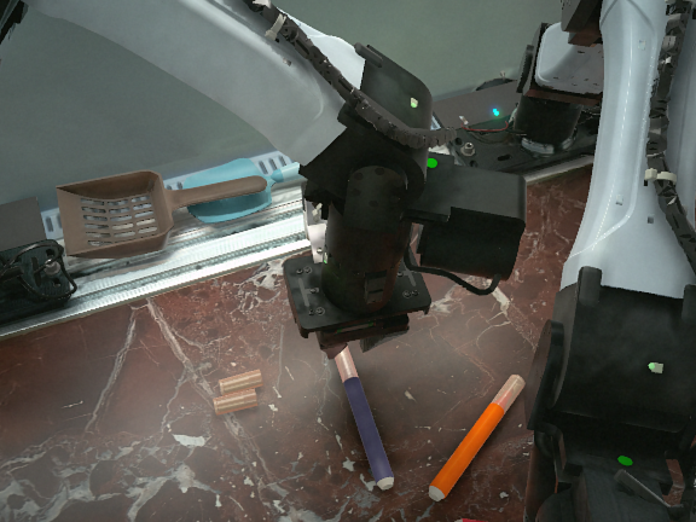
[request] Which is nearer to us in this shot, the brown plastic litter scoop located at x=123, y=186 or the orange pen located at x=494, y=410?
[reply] the orange pen
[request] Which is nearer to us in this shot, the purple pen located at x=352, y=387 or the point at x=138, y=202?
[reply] the purple pen located at x=352, y=387
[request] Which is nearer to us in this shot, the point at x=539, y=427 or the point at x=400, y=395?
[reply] the point at x=539, y=427
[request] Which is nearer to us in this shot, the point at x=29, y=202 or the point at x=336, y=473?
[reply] the point at x=336, y=473
